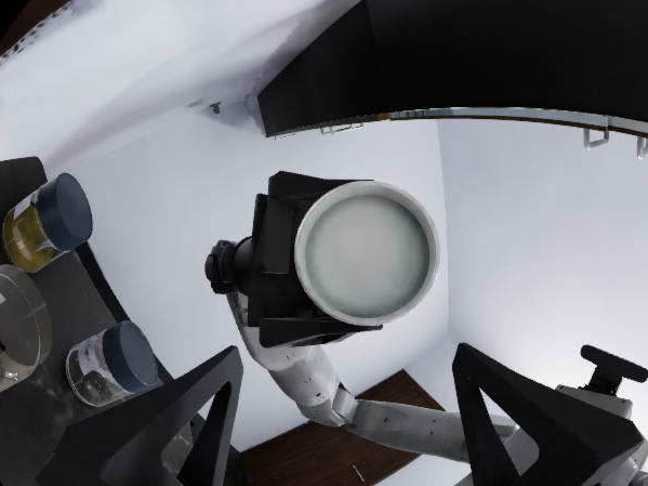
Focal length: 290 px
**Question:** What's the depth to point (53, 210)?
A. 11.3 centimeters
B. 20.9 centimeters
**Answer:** B.

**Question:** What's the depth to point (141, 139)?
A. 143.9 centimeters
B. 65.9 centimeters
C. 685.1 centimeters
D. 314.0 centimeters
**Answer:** A.

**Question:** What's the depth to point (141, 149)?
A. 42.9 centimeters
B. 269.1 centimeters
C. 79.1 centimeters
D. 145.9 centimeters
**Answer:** D.

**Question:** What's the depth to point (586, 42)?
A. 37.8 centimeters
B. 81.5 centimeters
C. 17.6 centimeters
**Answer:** C.

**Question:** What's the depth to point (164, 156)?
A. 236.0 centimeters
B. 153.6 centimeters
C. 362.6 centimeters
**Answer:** B.

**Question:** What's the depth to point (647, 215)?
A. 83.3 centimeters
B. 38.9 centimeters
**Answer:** A.

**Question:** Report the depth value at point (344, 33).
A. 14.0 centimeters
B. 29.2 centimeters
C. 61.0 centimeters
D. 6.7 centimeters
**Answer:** C.

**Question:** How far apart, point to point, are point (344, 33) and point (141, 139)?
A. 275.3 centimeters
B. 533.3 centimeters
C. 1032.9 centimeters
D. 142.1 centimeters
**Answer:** D.

